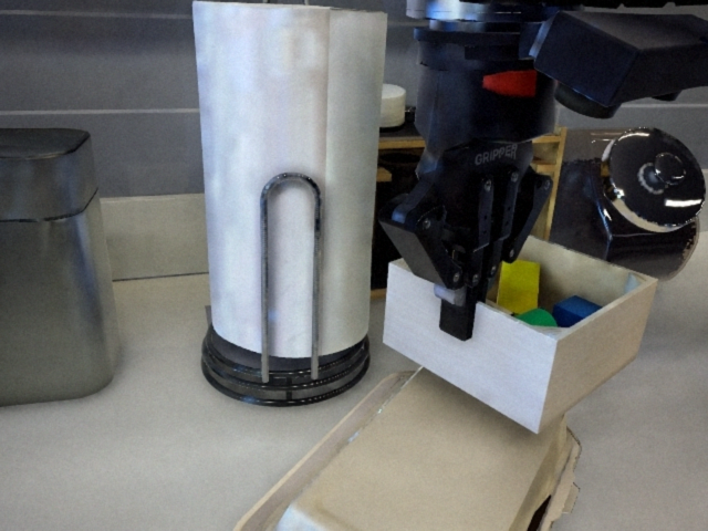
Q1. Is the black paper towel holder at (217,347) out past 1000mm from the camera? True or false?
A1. False.

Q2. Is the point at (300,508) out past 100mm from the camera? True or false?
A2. True.

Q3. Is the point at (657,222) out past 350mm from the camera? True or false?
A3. True.

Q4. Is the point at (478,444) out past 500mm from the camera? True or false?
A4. False.

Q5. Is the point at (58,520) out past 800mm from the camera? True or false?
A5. False.

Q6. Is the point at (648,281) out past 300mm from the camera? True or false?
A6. True.

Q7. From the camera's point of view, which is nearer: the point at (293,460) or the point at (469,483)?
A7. The point at (469,483).

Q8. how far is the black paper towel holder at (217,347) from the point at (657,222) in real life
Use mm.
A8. About 497mm.

